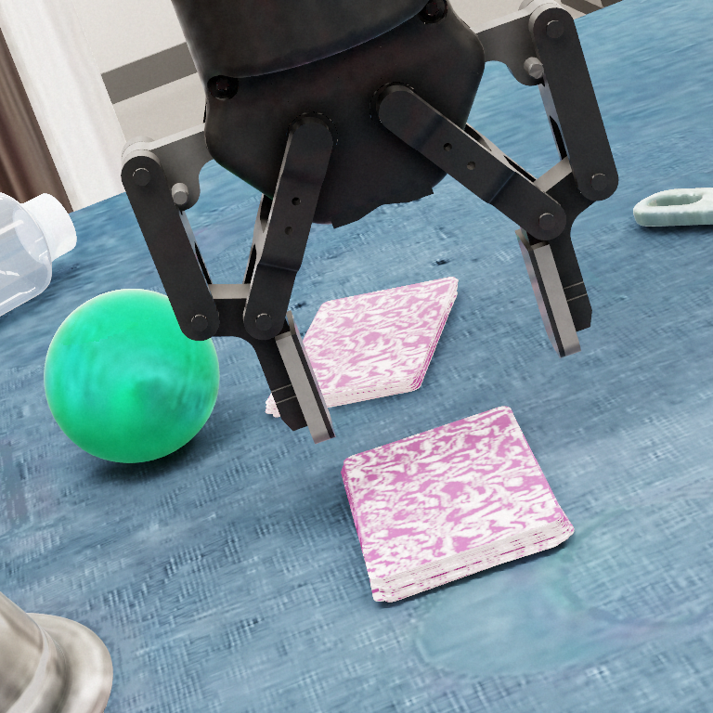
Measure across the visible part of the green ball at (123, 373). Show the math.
Actual size: about 6.2 cm
Endpoints: (66, 318), (192, 438)
Size in pixels = sqrt((192 - 66)^2 + (438 - 318)^2) = 174 px
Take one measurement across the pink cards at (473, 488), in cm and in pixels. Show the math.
Actual size: about 5.9 cm
Endpoints: (355, 528), (539, 467)
Size in pixels = sqrt((539 - 355)^2 + (528 - 467)^2) = 194 px
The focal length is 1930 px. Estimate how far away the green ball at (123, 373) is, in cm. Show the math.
Distance from the camera = focal length * actual size / size in pixels = 1930 * 6.2 / 174 = 68.8 cm
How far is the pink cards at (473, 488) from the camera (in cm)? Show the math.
Distance from the camera = focal length * actual size / size in pixels = 1930 * 5.9 / 194 = 58.7 cm
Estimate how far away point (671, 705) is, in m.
0.47
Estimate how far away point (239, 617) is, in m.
0.58
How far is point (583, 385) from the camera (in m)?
0.65
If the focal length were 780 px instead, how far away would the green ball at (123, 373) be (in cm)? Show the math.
Distance from the camera = focal length * actual size / size in pixels = 780 * 6.2 / 174 = 27.8 cm
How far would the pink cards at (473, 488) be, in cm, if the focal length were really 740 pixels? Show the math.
Distance from the camera = focal length * actual size / size in pixels = 740 * 5.9 / 194 = 22.5 cm
